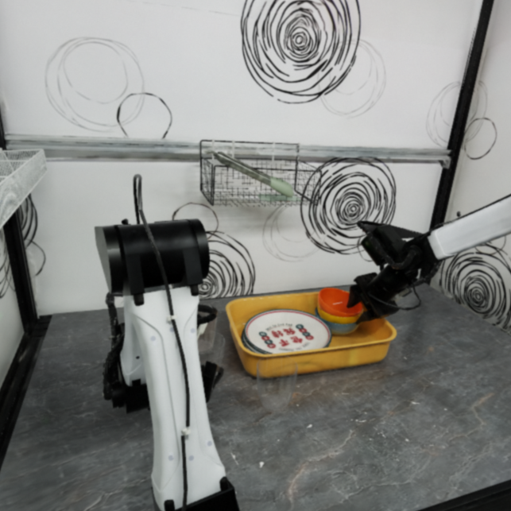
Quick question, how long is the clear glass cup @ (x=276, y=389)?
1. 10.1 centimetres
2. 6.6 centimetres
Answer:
1
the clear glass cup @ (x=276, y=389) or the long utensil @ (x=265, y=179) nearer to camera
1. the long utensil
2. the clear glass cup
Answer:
2
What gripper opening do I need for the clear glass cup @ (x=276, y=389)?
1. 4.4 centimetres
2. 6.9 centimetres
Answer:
2
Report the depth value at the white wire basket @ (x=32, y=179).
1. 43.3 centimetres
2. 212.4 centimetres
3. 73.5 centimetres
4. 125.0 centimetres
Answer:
3
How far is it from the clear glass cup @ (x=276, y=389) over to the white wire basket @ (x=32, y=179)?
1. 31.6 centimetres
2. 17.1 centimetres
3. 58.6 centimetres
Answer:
3
